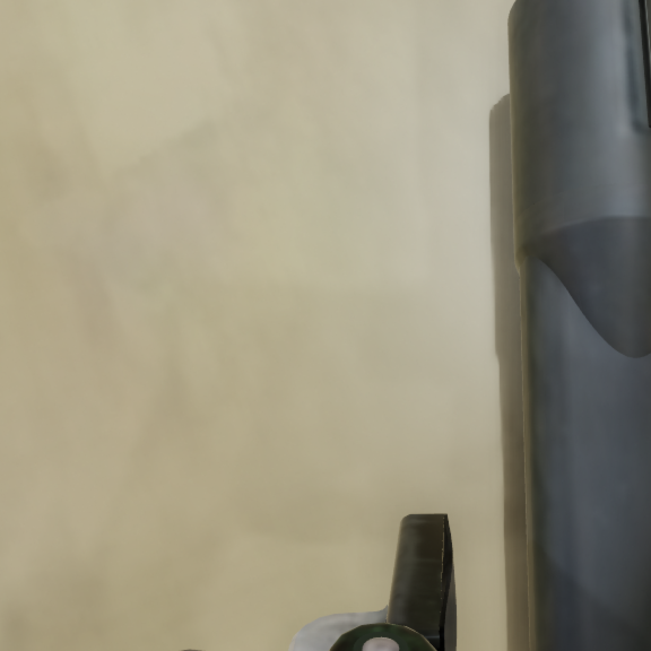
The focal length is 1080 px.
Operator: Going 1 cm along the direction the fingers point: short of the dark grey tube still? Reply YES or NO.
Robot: YES
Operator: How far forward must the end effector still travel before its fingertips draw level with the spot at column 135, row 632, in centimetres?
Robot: 1.4 cm
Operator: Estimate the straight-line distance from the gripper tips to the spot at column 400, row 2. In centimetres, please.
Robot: 13.2 cm
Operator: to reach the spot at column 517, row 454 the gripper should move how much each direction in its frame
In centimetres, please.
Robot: left by 1.6 cm / up by 0.4 cm / forward by 3.2 cm
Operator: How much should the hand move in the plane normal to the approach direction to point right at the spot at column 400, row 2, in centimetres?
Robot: left by 3.9 cm / up by 8.6 cm
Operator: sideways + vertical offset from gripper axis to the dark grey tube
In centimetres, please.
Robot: left by 0.3 cm / up by 4.5 cm
